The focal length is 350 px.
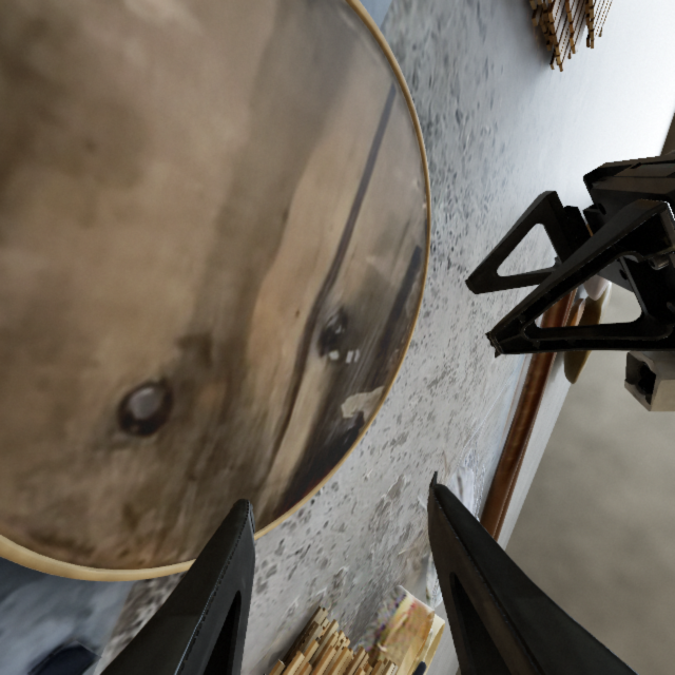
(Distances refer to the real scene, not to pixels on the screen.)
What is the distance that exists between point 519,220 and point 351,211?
120mm

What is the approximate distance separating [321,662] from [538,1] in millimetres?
616

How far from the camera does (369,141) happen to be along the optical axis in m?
0.205

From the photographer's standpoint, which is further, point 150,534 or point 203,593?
point 150,534

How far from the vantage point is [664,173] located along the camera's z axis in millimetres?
137

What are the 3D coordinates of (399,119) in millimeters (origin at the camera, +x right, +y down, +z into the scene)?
(38, -136, 220)

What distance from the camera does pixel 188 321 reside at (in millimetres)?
151

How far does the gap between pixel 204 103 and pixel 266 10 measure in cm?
4.7

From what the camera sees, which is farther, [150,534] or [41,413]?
[150,534]

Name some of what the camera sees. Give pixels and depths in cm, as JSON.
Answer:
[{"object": "bamboo slat mat", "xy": [602, 13], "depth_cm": 36.2}, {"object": "brown poles", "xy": [525, 419], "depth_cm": 95.5}]

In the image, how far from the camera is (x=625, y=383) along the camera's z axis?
226 mm

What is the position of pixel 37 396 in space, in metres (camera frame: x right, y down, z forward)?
(-0.100, 0.019, 0.117)

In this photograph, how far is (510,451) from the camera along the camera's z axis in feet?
3.328

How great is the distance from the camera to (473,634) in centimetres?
7.8

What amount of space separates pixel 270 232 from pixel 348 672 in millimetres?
385

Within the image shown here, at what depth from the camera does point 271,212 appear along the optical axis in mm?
167

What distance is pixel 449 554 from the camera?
0.263 ft

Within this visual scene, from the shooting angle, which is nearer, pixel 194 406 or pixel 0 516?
pixel 0 516
